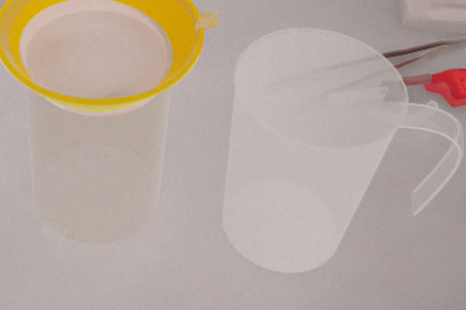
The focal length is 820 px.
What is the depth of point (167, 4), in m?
0.474
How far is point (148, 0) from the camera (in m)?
0.480
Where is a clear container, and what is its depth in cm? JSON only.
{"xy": [283, 181], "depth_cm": 44.1}
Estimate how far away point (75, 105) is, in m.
0.416
